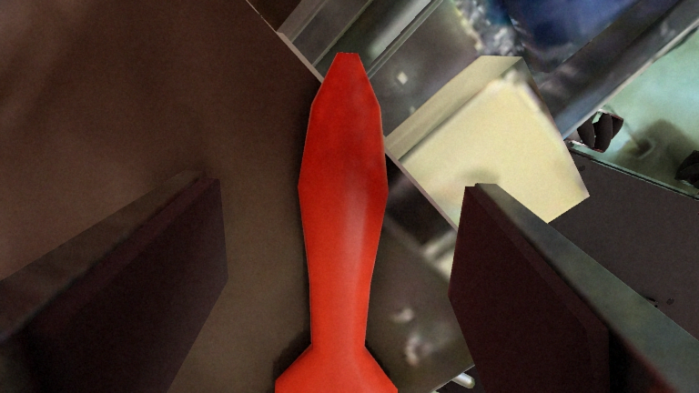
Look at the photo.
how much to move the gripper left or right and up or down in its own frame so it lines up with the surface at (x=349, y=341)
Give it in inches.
Right: 0.1in, then down: 1.3in
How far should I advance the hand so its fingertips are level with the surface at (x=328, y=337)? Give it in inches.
Roughly 0.3in
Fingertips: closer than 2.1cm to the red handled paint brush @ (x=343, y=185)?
Yep
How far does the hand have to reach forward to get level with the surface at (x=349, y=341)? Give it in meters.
Roughly 0.007m
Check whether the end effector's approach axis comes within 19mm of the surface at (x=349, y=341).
Nope
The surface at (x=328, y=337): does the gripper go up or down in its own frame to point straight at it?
Down
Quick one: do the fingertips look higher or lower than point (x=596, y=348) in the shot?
Higher
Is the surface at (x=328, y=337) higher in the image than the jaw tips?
Nope
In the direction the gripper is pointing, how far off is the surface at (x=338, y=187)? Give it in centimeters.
Roughly 0.6cm
